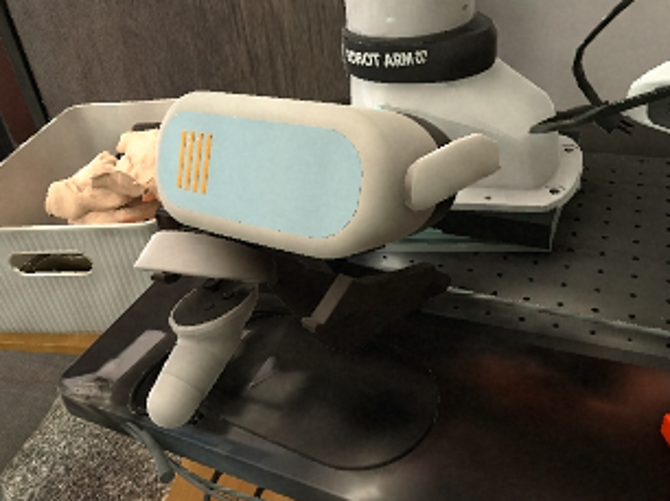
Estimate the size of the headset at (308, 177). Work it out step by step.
Real size ~ 17.7 cm
Endpoints: (155, 161), (455, 194)
Apparent size = sqrt((455 - 155)**2 + (194 - 161)**2) = 302 px
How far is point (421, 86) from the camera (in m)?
0.531
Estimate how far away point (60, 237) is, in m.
0.693
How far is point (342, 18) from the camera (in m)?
1.088
